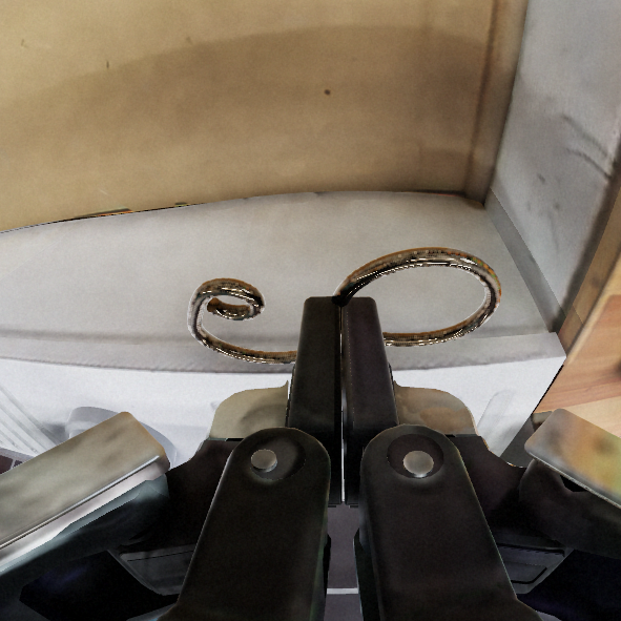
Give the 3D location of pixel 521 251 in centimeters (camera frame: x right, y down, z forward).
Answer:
(7.9, -2.1, 13.1)

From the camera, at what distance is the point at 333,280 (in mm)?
139

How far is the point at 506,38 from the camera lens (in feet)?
0.343

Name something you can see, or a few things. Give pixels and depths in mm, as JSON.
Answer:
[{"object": "looped wire", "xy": [352, 282], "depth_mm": 69}]

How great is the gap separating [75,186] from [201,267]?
9.6 centimetres

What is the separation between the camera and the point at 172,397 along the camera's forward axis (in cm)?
12.2

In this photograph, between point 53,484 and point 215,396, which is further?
point 215,396

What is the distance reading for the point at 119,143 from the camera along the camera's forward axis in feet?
0.506

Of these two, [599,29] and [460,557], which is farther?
[599,29]

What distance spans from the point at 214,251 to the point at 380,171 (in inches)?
3.29

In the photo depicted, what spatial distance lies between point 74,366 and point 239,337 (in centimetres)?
5.8

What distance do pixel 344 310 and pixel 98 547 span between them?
57 millimetres

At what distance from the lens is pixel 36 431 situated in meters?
0.165

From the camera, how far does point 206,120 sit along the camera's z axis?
0.490 ft

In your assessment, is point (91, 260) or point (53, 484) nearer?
point (53, 484)

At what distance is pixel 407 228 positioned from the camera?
0.516 feet

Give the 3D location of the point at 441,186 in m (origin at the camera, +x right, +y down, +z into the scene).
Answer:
(0.062, -0.058, 0.171)

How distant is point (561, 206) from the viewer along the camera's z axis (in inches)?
3.89
